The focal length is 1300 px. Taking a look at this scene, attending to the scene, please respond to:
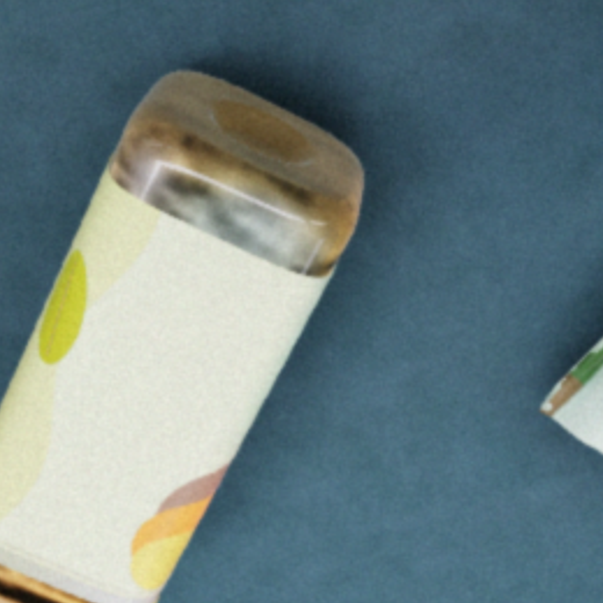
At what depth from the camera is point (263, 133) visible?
0.328m

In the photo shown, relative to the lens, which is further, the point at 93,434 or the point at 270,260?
the point at 93,434

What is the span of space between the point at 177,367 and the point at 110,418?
0.022m

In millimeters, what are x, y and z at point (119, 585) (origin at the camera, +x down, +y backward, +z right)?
(73, -342, -46)

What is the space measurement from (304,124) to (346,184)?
0.031 meters

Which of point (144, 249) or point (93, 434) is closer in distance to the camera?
point (144, 249)

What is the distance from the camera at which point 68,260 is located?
312mm

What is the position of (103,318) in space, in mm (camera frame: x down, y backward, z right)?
(4, -309, -46)

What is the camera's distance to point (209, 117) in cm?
30.9

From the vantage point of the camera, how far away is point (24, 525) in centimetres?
33.6

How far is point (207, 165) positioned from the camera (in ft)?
0.958

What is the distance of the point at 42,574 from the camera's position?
342 millimetres

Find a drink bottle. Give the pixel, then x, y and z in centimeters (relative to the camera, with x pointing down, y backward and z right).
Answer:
(59, 548), at (6.2, -33.8, -6.1)

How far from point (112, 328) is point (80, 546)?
6.3cm

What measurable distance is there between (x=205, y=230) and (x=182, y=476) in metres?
0.066

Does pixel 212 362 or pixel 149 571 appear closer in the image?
pixel 212 362

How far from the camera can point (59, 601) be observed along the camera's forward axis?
1.132ft

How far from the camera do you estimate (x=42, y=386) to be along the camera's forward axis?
0.320 metres
